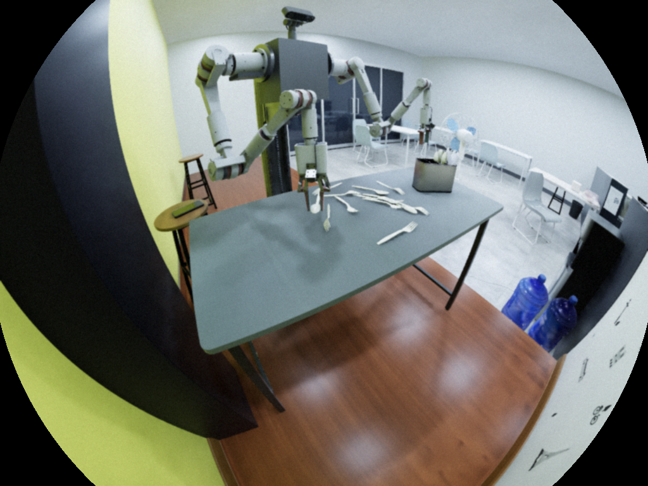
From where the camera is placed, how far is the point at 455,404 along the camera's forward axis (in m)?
0.782

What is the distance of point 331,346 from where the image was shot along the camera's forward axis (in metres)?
1.132

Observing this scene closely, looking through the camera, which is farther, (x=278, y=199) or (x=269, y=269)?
(x=278, y=199)

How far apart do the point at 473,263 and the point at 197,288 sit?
2156 millimetres

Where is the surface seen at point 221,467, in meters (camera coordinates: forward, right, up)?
(0.527, -0.406, -0.889)

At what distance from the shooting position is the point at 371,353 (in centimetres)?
108.4

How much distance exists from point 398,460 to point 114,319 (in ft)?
3.552

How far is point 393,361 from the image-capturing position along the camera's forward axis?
40.62 inches

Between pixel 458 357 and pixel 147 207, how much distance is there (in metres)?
2.003

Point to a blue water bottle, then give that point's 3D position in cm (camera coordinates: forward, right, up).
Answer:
[562, 323], at (80.2, 147.9, -49.6)

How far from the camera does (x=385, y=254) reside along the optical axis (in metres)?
0.576

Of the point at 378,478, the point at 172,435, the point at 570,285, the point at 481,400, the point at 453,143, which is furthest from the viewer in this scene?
the point at 453,143

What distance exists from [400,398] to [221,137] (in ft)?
4.258

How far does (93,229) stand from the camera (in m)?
0.222

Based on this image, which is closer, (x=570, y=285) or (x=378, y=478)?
(x=378, y=478)

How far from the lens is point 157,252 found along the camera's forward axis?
1.731 ft

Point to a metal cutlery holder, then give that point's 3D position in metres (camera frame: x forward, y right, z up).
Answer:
(424,179), at (0.863, 0.417, 0.263)

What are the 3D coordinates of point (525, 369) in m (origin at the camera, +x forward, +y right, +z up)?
(0.815, 1.164, -0.733)

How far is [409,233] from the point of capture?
649 millimetres
